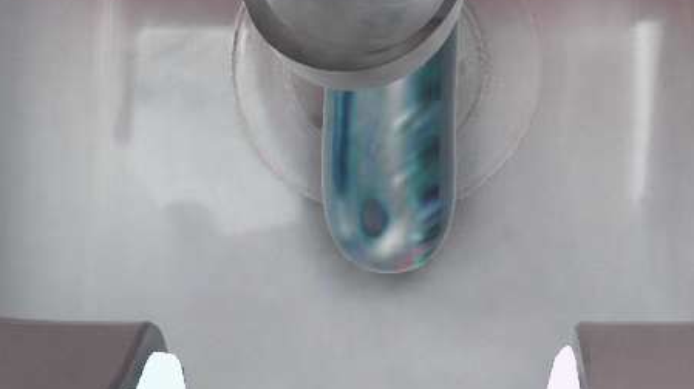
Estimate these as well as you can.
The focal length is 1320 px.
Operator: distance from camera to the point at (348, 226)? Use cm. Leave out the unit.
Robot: 24.2
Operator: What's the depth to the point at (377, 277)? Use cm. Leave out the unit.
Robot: 26.4
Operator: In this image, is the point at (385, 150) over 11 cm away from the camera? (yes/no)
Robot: Yes
